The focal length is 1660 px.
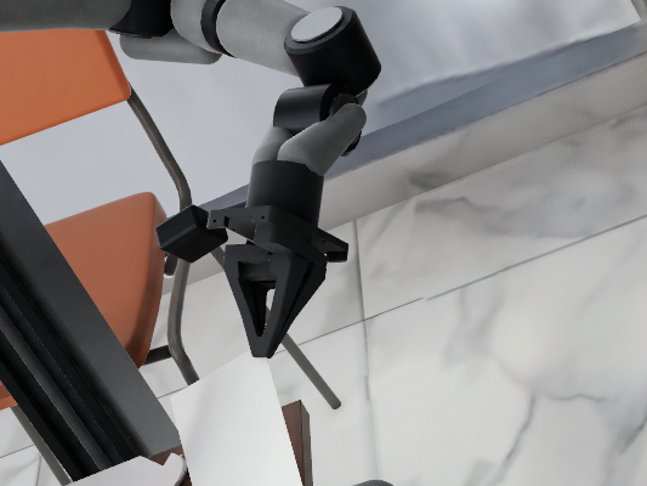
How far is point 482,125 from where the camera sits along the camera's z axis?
2.886m

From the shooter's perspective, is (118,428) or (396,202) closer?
(118,428)

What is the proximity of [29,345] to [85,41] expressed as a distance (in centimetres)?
64.9

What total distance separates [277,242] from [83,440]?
2.383ft

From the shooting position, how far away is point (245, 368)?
1.245 m

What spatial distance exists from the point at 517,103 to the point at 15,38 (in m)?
0.938

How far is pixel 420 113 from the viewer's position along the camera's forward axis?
287.9 cm

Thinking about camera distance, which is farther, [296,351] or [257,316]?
[296,351]

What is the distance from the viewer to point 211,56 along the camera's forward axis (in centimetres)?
150.5

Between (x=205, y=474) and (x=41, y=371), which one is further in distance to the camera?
(x=41, y=371)

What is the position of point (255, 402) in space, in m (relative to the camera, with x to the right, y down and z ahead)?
(-0.050, 0.118, 1.231)

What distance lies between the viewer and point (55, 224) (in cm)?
241.0

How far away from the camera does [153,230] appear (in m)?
2.286

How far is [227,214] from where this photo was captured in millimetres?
1232

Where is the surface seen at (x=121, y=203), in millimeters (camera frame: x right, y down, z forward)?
(-288, -56, 2371)

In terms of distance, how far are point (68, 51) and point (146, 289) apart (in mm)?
386

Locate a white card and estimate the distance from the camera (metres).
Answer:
[222,410], 1.246 metres

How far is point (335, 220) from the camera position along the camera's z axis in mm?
2986
